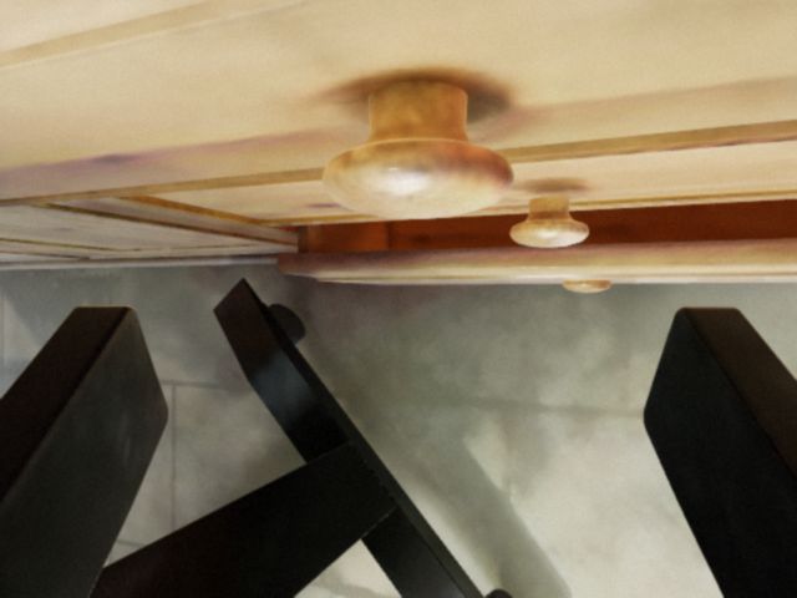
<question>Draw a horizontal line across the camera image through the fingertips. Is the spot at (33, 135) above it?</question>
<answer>yes</answer>
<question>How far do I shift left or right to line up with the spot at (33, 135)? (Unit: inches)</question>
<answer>4.0 in to the left</answer>
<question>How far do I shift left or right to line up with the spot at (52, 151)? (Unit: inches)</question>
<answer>4.2 in to the left</answer>
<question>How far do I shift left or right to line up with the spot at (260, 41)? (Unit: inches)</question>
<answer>1.0 in to the left</answer>
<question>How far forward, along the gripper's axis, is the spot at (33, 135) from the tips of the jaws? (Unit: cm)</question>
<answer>8.9 cm</answer>
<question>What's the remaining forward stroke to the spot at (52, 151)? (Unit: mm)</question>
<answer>103 mm</answer>
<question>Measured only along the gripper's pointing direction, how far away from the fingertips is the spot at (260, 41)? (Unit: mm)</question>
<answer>41 mm</answer>
